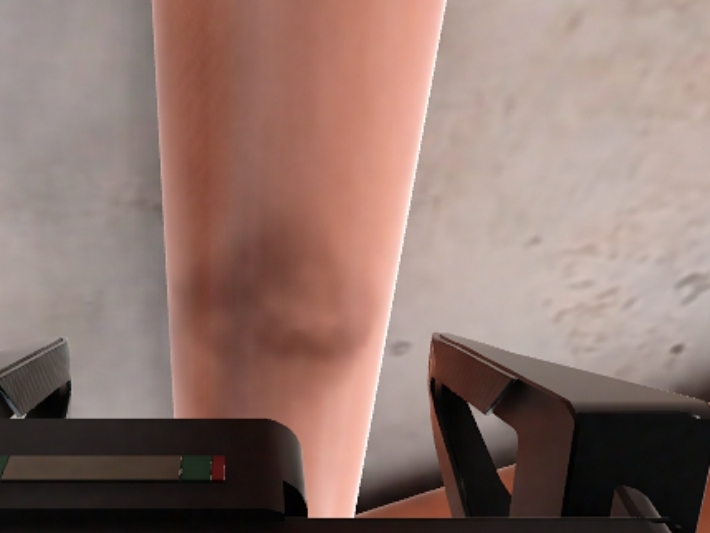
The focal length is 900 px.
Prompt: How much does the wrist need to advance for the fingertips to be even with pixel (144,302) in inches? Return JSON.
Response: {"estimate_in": 2.4}

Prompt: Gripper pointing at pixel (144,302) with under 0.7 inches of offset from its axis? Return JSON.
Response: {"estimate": false}

